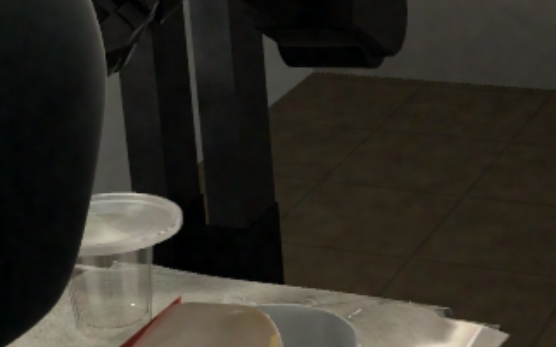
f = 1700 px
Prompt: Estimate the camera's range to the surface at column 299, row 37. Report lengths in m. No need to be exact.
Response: 1.5 m

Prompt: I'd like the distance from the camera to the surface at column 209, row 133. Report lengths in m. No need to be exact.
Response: 1.8 m

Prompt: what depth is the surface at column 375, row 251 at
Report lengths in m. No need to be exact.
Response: 3.2 m

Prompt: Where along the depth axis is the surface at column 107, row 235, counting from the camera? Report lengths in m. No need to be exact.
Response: 1.2 m

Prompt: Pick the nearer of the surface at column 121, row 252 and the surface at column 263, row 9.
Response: the surface at column 121, row 252

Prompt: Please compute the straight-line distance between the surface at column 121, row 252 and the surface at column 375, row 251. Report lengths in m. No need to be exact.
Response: 2.0 m

